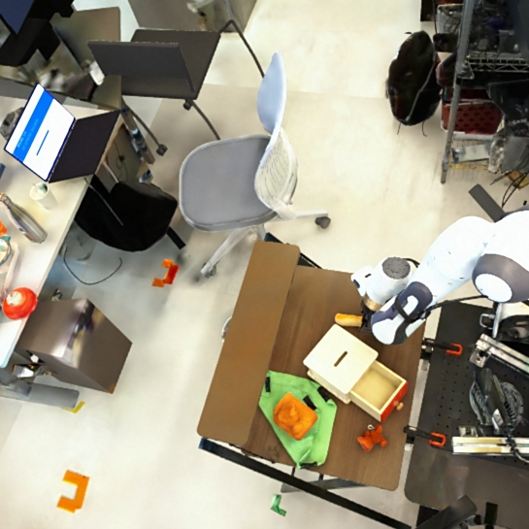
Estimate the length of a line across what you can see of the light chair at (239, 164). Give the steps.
Physical size ≈ 50.8 cm
Edge pixels: (179, 183), (293, 149)
Size in pixels = √((293 - 179)² + (183 - 149)²) = 119 px
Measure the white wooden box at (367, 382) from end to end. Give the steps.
Physical size ≈ 28.4 cm
Edge pixels: (317, 345), (401, 408)
Size in pixels = √((401 - 317)² + (408 - 345)²) = 105 px
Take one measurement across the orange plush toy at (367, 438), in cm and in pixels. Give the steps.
Physical size ≈ 6.6 cm
Edge pixels: (359, 442), (381, 434)
Size in pixels = √((381 - 359)² + (442 - 434)²) = 23 px
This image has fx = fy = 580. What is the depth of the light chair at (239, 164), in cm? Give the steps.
Distance = focal length · physical size / size in pixels = 580 · 50.8 / 119 = 247.6 cm
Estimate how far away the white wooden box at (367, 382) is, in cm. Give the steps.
Distance = focal length · physical size / size in pixels = 580 · 28.4 / 105 = 156.9 cm
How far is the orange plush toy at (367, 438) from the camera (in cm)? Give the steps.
Distance = focal length · physical size / size in pixels = 580 · 6.6 / 23 = 166.4 cm
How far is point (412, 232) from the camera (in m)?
2.66
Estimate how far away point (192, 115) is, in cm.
322.8
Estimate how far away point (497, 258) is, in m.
1.03
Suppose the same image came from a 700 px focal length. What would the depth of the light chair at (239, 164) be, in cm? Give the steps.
Distance = focal length · physical size / size in pixels = 700 · 50.8 / 119 = 298.8 cm
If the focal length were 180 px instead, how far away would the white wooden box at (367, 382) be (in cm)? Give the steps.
Distance = focal length · physical size / size in pixels = 180 · 28.4 / 105 = 48.7 cm
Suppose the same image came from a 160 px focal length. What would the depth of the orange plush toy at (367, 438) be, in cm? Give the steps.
Distance = focal length · physical size / size in pixels = 160 · 6.6 / 23 = 45.9 cm
